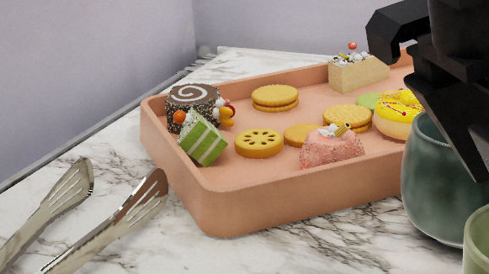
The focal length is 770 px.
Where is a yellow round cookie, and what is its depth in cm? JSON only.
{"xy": [274, 139], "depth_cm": 70.2}
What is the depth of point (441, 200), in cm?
54.8
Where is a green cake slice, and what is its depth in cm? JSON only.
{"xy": [196, 134], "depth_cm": 67.4}
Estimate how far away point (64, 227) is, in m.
0.637
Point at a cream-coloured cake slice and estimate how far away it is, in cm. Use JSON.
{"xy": [343, 70], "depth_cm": 81.3}
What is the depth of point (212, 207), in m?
0.602
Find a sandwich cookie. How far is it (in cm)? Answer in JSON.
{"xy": [273, 96], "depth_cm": 79.2}
